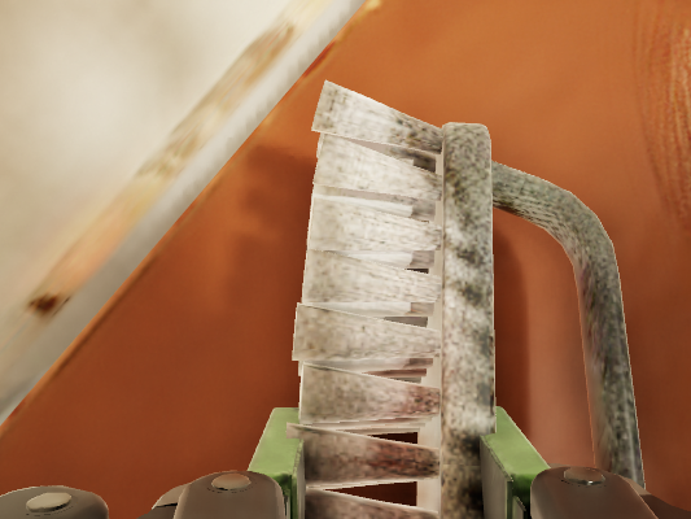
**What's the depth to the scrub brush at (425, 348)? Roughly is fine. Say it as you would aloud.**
eleven centimetres

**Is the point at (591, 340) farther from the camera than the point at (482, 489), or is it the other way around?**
the point at (591, 340)

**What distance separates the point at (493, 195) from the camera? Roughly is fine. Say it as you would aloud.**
thirteen centimetres

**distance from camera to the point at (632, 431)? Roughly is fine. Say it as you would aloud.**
eleven centimetres

